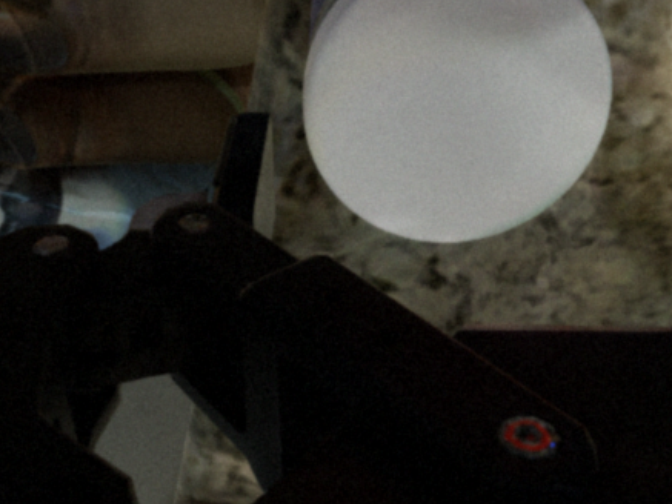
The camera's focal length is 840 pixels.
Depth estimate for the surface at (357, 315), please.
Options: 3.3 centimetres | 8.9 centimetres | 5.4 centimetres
8.9 centimetres
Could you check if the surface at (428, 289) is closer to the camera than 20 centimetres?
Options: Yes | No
No
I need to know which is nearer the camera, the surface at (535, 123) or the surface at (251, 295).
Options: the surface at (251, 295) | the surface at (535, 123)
the surface at (251, 295)
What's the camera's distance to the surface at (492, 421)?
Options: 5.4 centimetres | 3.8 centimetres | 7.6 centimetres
7.6 centimetres
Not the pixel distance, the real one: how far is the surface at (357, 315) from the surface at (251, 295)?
1.3 centimetres
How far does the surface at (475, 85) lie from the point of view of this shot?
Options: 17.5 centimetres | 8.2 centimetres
17.5 centimetres
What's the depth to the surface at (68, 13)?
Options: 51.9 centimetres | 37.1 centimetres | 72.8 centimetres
51.9 centimetres
